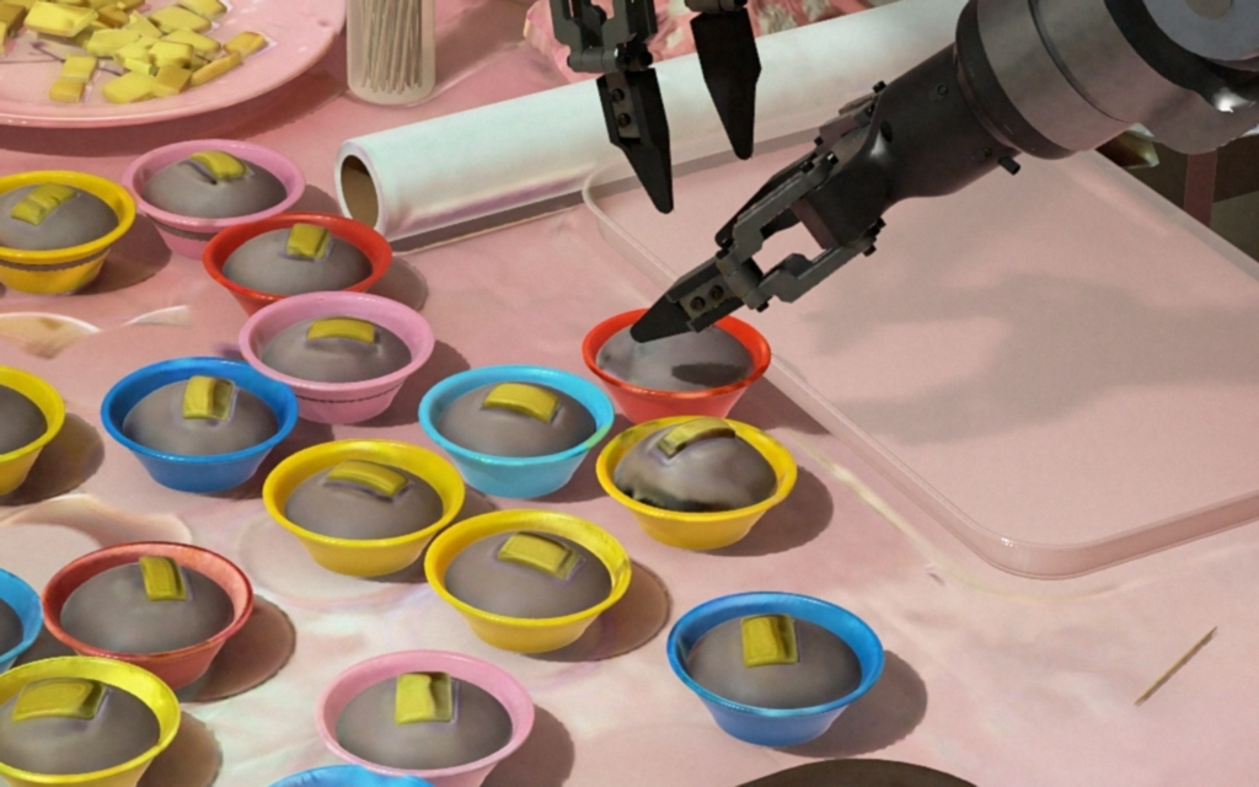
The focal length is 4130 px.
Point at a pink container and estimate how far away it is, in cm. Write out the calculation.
Location: (289, 176)
Endpoints: (122, 185), (306, 185)
Apparent size = 306 - 122 = 184 px
Physical size ~ 7.9 cm
Depth = focal length * physical size / apparent size = 4130 * 7.9 / 184 = 177.3 cm
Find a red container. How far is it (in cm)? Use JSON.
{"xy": [108, 601], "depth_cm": 149.0}
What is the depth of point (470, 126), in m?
1.789
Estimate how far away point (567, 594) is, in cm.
151.5
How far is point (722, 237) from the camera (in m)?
1.681
